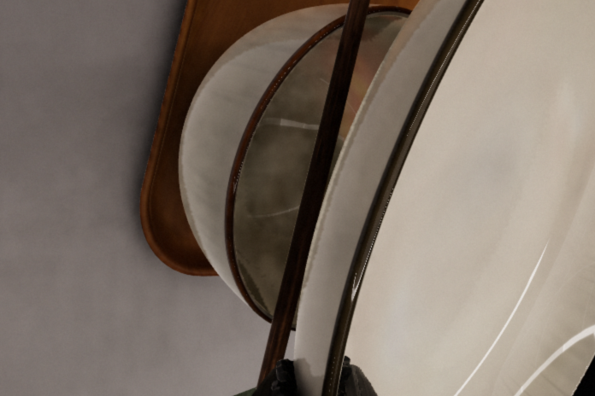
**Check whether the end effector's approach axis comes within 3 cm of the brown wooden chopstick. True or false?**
false

